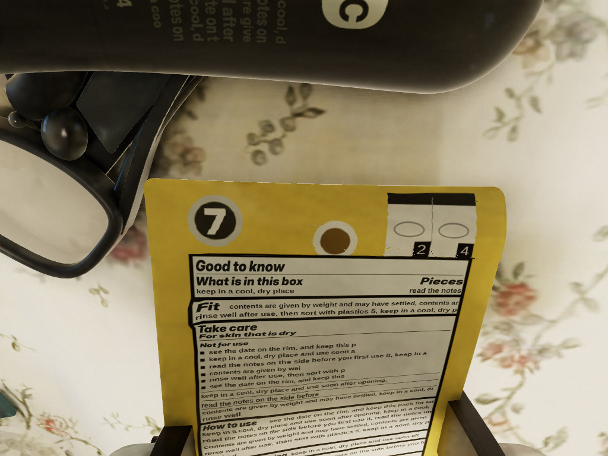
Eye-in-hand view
Between the yellow package near (325, 355) and the spot at (378, 145), what's the distance in cm? 6.8 cm
How far back from the lens is the spot at (196, 59) in cm? 10.3 cm
I'd like the distance from the camera to the spot at (236, 423). Measure in cm. 12.0 cm
Is the distance from the camera to the yellow package near (325, 355) smaller than the distance from the camera to the spot at (378, 145)? yes
Estimate the camera's range to the spot at (164, 442). Measure in cm. 11.0 cm
Between the spot at (196, 59) and the spot at (256, 377), how far is it in cm? 7.6 cm
